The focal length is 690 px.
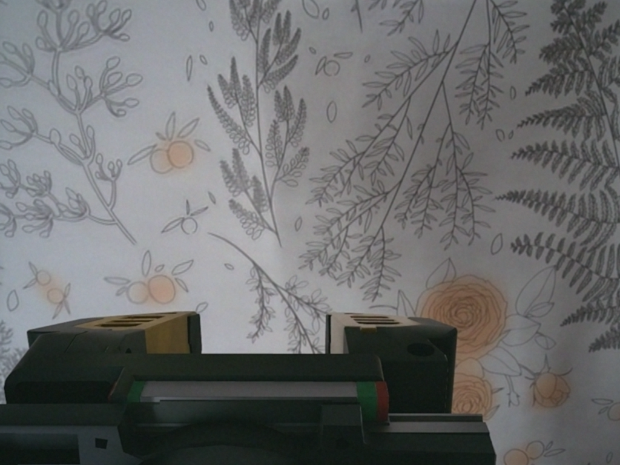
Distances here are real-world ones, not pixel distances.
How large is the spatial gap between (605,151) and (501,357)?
99 mm

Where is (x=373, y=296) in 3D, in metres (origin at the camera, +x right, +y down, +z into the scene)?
(0.027, 0.027, 0.296)

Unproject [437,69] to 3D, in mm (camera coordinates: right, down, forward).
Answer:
(49, -63, 268)

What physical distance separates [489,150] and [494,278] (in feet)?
0.184

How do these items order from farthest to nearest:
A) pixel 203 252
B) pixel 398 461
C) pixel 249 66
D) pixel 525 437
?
pixel 525 437 > pixel 203 252 > pixel 249 66 > pixel 398 461

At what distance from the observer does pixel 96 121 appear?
265mm

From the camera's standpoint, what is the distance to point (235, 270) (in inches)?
11.34

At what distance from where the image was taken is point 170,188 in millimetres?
275

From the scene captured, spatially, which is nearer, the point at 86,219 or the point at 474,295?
the point at 86,219

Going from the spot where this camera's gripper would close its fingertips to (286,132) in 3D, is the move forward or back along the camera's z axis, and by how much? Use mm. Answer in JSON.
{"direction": "forward", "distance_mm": 54}

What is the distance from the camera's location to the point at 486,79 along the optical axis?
270 mm

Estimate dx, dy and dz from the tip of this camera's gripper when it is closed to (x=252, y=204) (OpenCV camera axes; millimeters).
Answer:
(-8, -42, 62)

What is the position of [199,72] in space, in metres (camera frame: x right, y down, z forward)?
(-0.042, -0.061, 0.262)

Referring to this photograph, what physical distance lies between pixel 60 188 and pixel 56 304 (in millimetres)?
50

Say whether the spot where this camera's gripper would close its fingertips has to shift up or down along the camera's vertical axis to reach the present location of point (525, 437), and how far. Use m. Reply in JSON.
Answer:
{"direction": "down", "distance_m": 0.065}

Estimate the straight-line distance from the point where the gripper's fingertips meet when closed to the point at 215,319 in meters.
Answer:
0.081

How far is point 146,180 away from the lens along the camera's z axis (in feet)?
0.898

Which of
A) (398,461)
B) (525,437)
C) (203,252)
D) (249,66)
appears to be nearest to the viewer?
(398,461)

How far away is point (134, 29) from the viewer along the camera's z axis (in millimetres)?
256

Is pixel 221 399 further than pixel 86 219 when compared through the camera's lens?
No

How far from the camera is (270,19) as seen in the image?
25.8 cm

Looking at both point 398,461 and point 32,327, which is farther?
point 32,327

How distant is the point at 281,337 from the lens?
0.299m

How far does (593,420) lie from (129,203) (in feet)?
0.759

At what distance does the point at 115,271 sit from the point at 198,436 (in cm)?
18.0

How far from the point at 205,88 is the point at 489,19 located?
11.1 centimetres

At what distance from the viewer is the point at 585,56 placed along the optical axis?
0.270 metres
